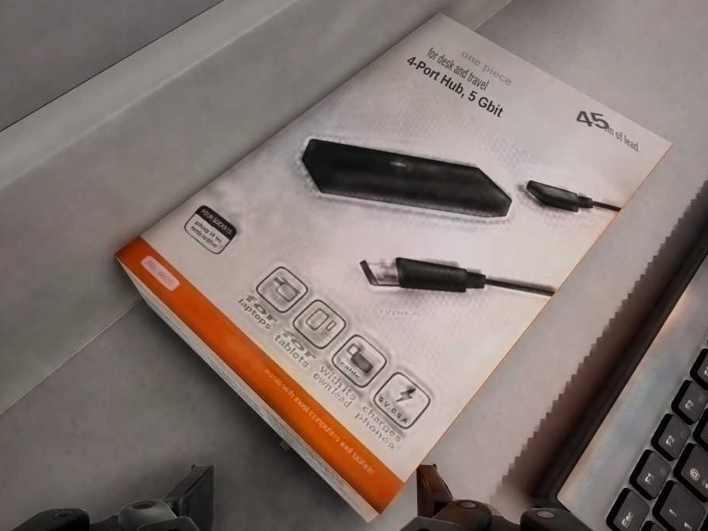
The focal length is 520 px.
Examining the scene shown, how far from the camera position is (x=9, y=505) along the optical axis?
0.609 feet

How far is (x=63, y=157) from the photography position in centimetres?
13.7

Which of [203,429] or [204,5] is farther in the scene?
[203,429]

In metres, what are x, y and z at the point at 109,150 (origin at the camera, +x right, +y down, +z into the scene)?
(-0.070, -0.033, 0.149)

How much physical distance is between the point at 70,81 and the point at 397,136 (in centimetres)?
12.4

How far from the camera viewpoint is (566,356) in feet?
0.788

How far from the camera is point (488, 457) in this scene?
0.216 metres

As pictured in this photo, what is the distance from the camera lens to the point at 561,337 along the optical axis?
0.800ft

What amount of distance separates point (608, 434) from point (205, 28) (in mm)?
204

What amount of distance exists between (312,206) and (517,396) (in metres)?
0.121

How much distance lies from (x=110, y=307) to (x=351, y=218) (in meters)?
0.104

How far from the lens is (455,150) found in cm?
21.8

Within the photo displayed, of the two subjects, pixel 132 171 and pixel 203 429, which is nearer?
pixel 132 171

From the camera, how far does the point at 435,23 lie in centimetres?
25.8

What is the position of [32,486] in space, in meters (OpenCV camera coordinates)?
(-0.118, 0.081, 0.189)

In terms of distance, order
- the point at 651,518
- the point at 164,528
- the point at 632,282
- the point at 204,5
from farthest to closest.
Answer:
the point at 632,282 > the point at 651,518 > the point at 204,5 > the point at 164,528

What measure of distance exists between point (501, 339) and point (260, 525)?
0.112 metres

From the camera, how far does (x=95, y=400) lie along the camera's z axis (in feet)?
0.670

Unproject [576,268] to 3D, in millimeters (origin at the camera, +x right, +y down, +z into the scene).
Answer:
(110, 2, 261)

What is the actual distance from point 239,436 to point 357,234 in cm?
9.2

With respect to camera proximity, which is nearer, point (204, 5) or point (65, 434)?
point (204, 5)

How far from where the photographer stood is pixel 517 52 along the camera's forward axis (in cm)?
32.0

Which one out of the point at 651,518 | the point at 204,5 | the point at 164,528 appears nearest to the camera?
the point at 164,528
